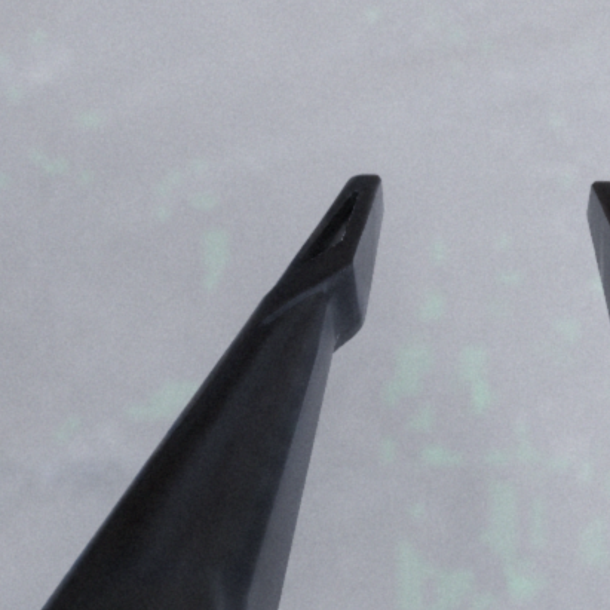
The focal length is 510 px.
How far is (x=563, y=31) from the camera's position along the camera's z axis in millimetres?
196

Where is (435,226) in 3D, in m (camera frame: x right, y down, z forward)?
(0.049, -0.029, 0.185)

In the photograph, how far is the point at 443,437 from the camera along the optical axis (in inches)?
7.15

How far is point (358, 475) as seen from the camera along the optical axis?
18.3cm

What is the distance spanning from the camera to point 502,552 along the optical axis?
0.181 metres

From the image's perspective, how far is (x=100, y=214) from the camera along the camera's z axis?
0.617 feet

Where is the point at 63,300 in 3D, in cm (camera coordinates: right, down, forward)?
(-6.5, -0.8, 18.8)

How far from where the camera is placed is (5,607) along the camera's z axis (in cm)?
19.0

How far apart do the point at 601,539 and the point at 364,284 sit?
153mm

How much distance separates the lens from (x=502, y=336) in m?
0.183

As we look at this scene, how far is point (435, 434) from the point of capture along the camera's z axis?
18.2 cm

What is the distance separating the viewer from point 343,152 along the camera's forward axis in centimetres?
18.7

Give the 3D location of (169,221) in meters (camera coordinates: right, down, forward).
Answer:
(-0.039, -0.031, 0.188)
